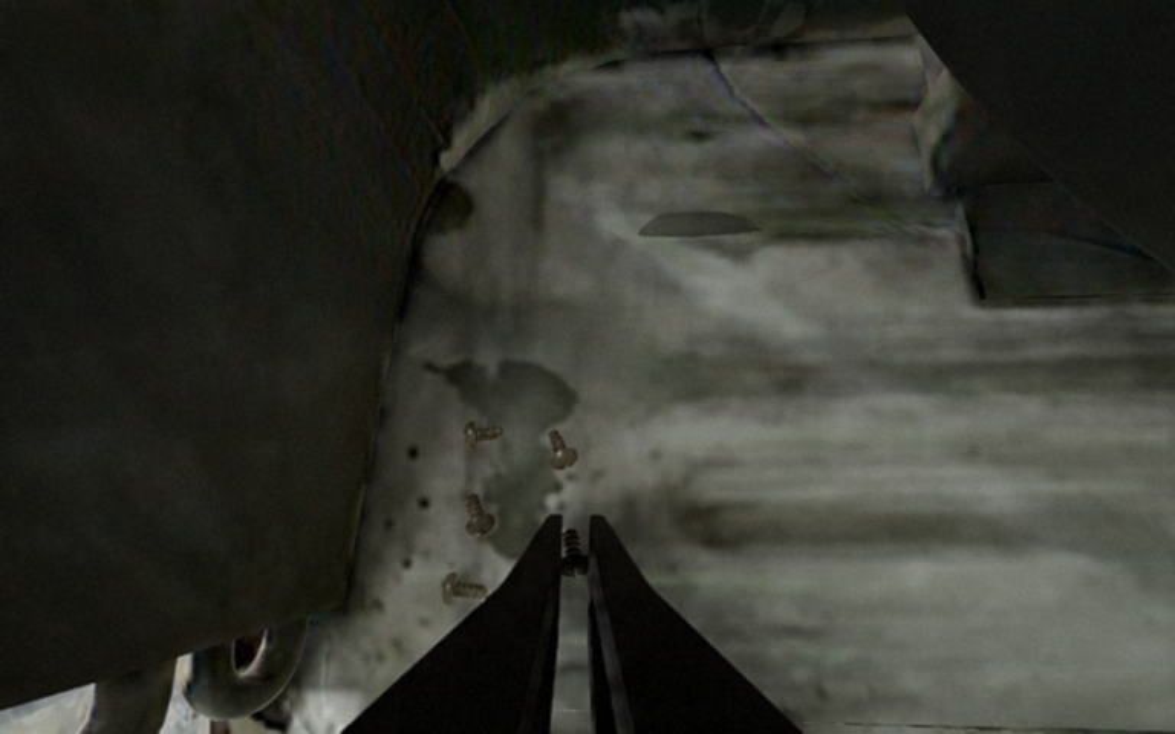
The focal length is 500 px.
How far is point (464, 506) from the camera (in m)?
0.135
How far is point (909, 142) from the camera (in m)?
0.158
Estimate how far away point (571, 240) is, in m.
0.158
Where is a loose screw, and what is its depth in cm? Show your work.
Pixel: (576, 563)
Edges: (575, 529), (575, 577)
Size in the image = 577 − 529 = 48 px
Real size ≈ 1.0 cm
Distance = focal length × real size / size in the image = 500 × 1.0 / 48 = 10.4 cm
